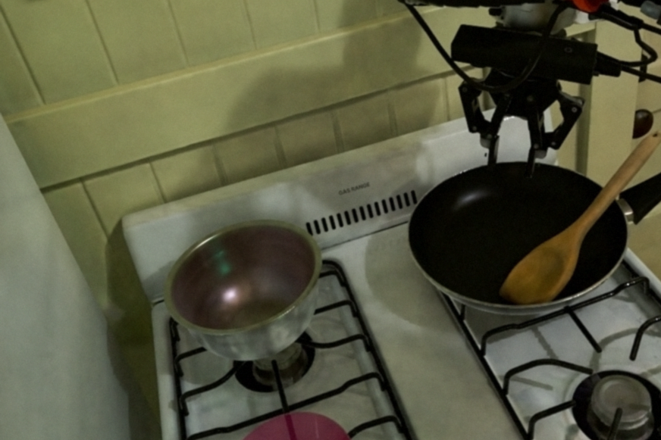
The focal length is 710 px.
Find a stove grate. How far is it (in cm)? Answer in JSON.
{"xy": [524, 434], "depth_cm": 71.8}
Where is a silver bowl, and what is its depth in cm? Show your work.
Pixel: (239, 317)
Edges: (196, 339), (305, 231)
Span in the image = √((305 − 196)² + (339 − 231)²) = 153 px
True span ≈ 17.1 cm
Distance from the camera = focal length × true span ÷ span in the image = 710 × 17.1 ÷ 153 = 79.4 cm
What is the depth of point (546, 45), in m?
0.67
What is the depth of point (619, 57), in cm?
108.0
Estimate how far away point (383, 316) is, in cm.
87.1
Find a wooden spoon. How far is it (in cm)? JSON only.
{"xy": [552, 262], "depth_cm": 84.1}
